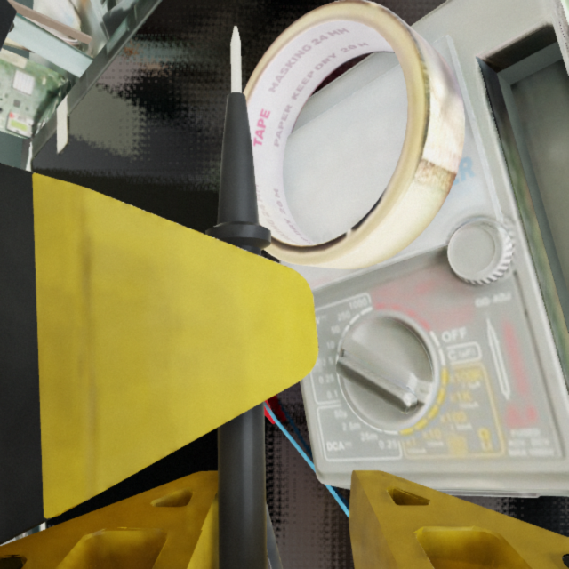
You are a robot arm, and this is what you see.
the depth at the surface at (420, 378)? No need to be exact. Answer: 7 in
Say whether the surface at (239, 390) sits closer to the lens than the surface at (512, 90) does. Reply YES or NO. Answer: YES
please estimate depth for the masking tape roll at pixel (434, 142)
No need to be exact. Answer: 6 in
